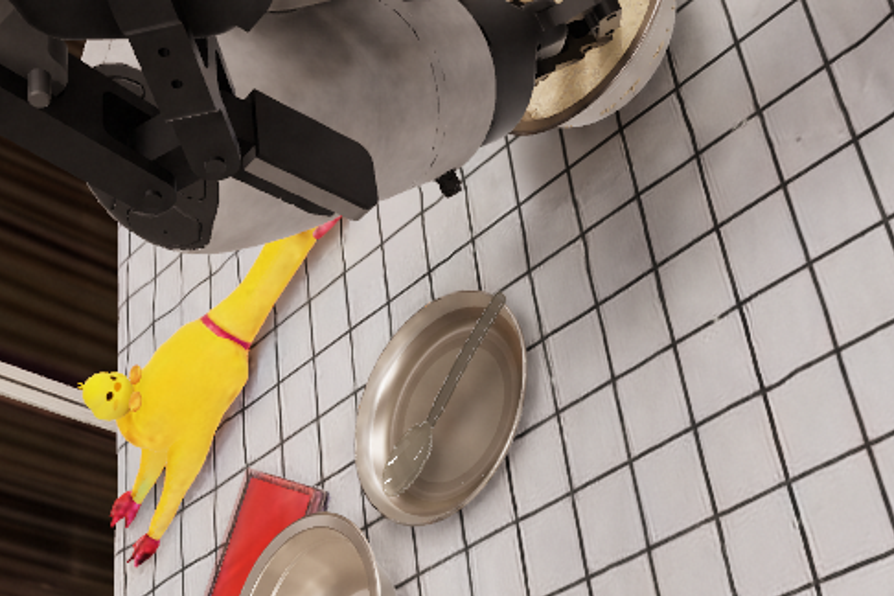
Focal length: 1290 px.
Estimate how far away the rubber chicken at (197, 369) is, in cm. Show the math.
Physical size ≈ 6.3 cm
Edge pixels: (158, 347), (238, 392)
Apparent size = √((238 − 158)² + (392 − 347)²) = 92 px
Depth = focal length × physical size ÷ apparent size = 1290 × 6.3 ÷ 92 = 88.3 cm
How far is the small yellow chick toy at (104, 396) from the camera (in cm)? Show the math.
Physical size ≈ 3.4 cm
Edge pixels: (84, 401), (134, 390)
Apparent size = √((134 − 84)² + (401 − 390)²) = 51 px
Depth = focal length × physical size ÷ apparent size = 1290 × 3.4 ÷ 51 = 86.0 cm
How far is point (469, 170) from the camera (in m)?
0.796
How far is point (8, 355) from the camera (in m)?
1.343
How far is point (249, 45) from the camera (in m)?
0.459
